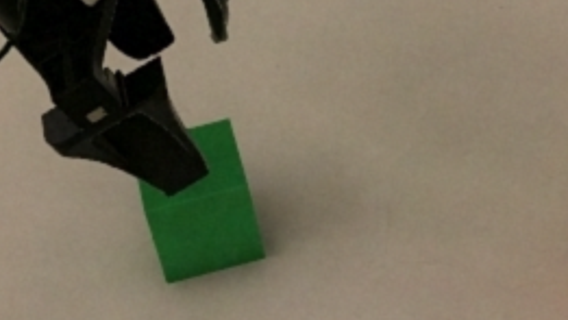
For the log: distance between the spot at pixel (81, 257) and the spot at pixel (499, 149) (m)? 0.216 m.
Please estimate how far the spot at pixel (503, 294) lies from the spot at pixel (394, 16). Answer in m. 0.219 m.
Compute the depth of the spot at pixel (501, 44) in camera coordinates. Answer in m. 0.843 m.
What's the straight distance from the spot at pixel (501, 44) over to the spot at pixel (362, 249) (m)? 0.163 m.
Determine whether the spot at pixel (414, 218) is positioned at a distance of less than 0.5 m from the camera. No.
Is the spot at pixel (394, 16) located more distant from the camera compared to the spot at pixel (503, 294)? Yes.
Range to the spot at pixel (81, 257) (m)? 0.776 m.
